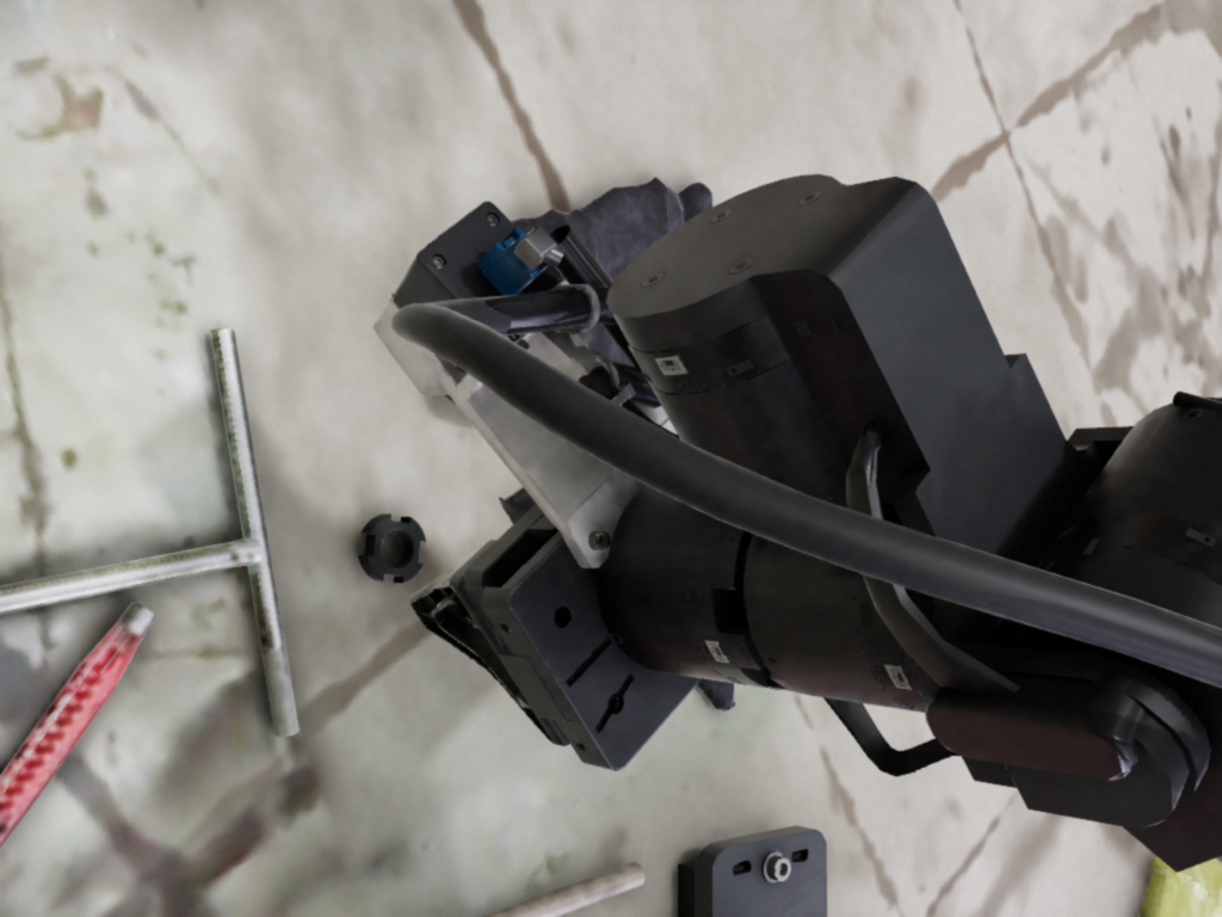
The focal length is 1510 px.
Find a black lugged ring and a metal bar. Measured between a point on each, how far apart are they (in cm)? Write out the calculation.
Black lugged ring: pixel (412, 545), depth ≈ 54.1 cm
Metal bar: pixel (635, 873), depth ≈ 60.1 cm
Difference across the image ≈ 15.7 cm
Depth difference = 60.1 - 54.1 = 6.0 cm
Straight-line distance = sqrt(difference across the image^2 + depth difference^2) = sqrt(15.7^2 + 6.0^2) = 16.8 cm
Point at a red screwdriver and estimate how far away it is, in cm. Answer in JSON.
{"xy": [90, 697], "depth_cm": 45.7}
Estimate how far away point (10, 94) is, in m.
0.459
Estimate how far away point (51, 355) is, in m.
0.465
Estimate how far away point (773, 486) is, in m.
0.240
